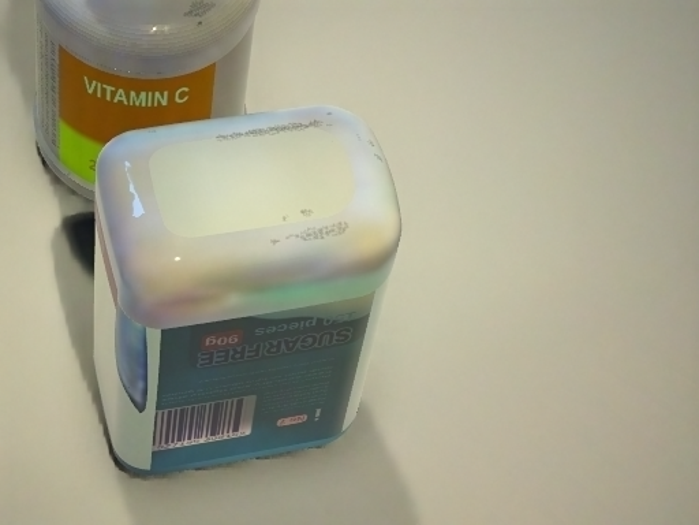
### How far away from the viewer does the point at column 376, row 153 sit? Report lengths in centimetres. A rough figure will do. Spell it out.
forty-five centimetres

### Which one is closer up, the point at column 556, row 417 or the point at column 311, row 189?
the point at column 311, row 189

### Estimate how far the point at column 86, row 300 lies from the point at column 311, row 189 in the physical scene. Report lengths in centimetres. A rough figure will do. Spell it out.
eleven centimetres

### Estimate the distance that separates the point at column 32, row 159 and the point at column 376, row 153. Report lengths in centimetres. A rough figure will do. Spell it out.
thirteen centimetres

